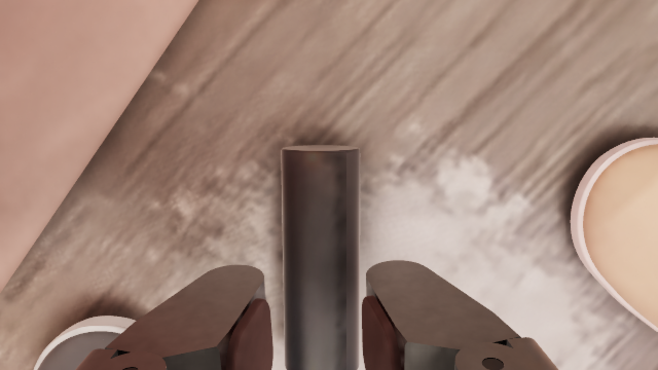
Input: How far from the black cylinder at 325,187 is point 95,143 in mm?
Output: 92
Input: Find the depth of the black cylinder at 325,187. Report lengths in mm.
Output: 213
Input: I'd like the distance from the camera to point 649,239. Report lengths in mm.
Output: 215
Input: need distance point 349,196 to point 57,206
Report lengths in mm.
Output: 119
Input: How far off is point 57,206 from whoever took this picture in mm?
Output: 238
Input: Give me the depth of point 95,143. Report lengths in mm.
Output: 228
